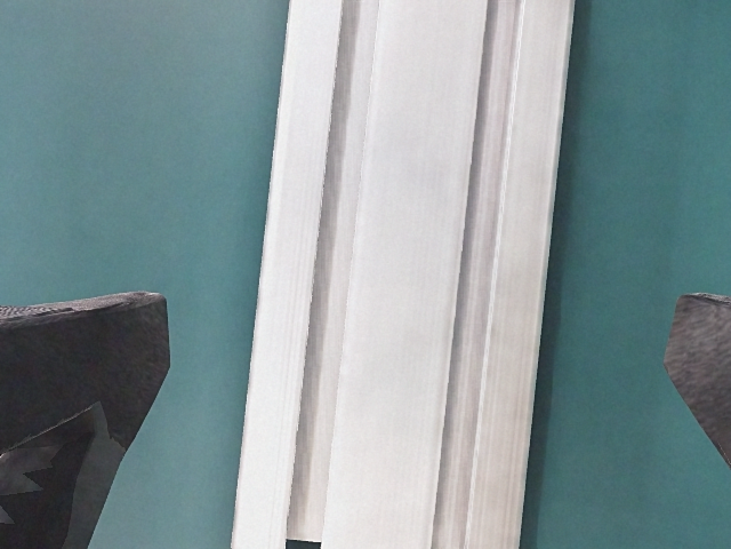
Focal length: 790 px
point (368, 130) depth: 17 cm
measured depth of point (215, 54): 20 cm
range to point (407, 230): 17 cm
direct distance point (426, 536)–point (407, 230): 6 cm
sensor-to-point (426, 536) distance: 17 cm
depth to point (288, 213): 17 cm
